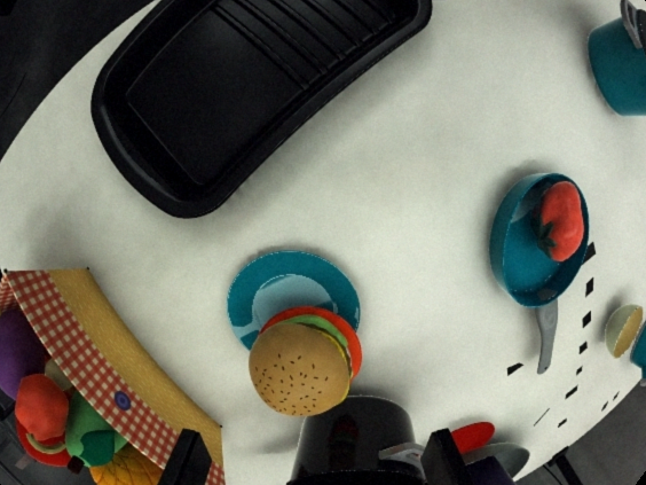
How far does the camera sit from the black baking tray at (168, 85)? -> I'd say 16.4 cm.
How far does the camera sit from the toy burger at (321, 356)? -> I'd say 15.5 cm.
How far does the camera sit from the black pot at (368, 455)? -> I'd say 15.5 cm.
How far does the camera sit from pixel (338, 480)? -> I'd say 21.2 cm.
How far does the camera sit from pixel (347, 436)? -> I'd say 17.4 cm.
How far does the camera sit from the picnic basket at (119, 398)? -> I'd say 15.2 cm.
